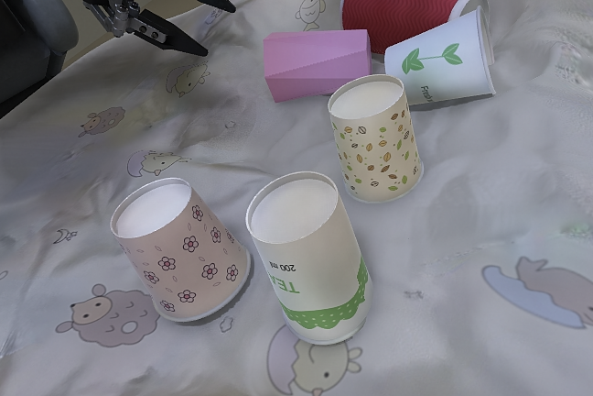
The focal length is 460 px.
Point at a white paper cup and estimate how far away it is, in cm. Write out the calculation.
Pixel: (462, 42)
Edges: (433, 28), (445, 99)
Size in pixels = √((445 - 433)² + (99 - 28)²) = 72 px
True size ≈ 5.8 cm
Depth = focal length × true size / size in pixels = 460 × 5.8 / 72 = 37.1 cm
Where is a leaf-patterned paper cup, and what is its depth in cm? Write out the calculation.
Pixel: (382, 167)
Edges: (359, 78), (390, 201)
Size in pixels = √((390 - 359)² + (201 - 78)²) = 127 px
True size ≈ 9.2 cm
Depth = focal length × true size / size in pixels = 460 × 9.2 / 127 = 33.3 cm
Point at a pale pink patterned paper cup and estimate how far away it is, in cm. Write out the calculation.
Pixel: (193, 277)
Edges: (148, 184), (218, 309)
Size in pixels = √((218 - 148)² + (309 - 184)²) = 143 px
True size ≈ 9.5 cm
Depth = focal length × true size / size in pixels = 460 × 9.5 / 143 = 30.6 cm
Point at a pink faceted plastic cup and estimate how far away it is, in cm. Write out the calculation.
Pixel: (311, 60)
Edges: (264, 68), (371, 61)
Size in pixels = √((371 - 264)² + (68 - 61)²) = 107 px
True size ≈ 10.5 cm
Depth = focal length × true size / size in pixels = 460 × 10.5 / 107 = 45.1 cm
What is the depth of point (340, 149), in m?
0.32
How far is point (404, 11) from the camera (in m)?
0.43
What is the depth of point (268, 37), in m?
0.45
